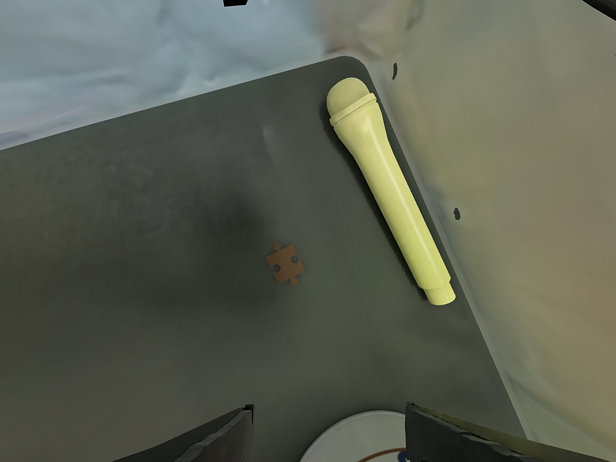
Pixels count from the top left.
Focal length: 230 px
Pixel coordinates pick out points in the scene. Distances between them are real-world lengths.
- est. distance the spot at pixel column 355, row 435 to the spot at pixel column 422, row 265: 6in
- camera range to the spot at pixel column 422, row 265: 9in
- camera depth of the yellow toy microphone at column 415, row 238: 9in
- the spot at pixel column 401, row 184 distance from lens: 9in
- range to the spot at pixel column 356, row 83: 9in
